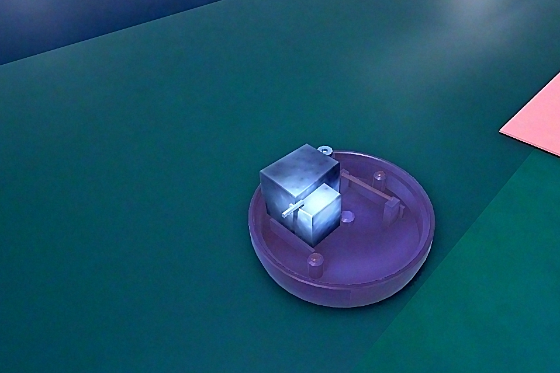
the purple housing width, estimated:
62 millimeters
